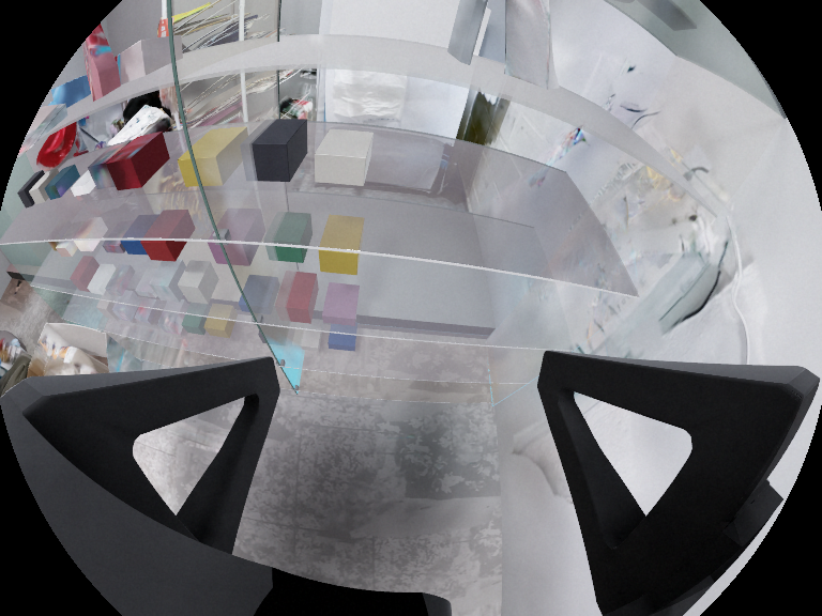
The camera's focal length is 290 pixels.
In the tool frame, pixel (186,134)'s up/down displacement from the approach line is 171 millimetres up.
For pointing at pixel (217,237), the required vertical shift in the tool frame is up.
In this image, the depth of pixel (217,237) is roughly 367 millimetres.
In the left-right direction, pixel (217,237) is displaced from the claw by 293 millimetres left.
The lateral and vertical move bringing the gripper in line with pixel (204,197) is 276 millimetres left and 96 millimetres up.
